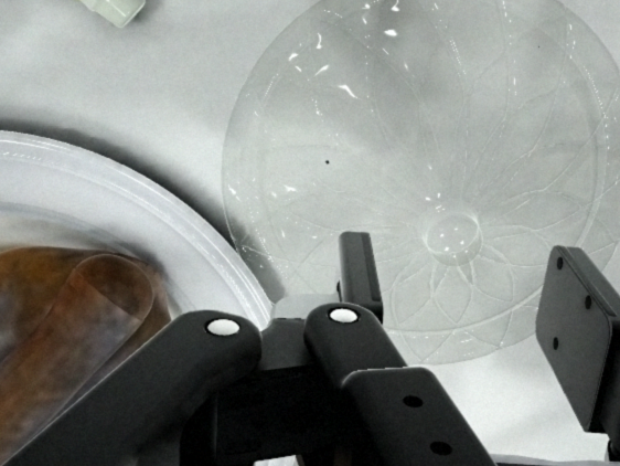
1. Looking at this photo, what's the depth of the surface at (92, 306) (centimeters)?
Close to 22.9 centimeters.
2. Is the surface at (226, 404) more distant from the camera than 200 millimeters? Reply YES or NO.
NO
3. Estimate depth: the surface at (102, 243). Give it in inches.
Close to 9.9 inches.
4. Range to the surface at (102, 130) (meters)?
That's 0.241 meters.
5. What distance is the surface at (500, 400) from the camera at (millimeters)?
276 millimeters, roughly.
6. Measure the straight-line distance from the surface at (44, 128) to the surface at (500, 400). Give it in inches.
Around 6.8 inches.
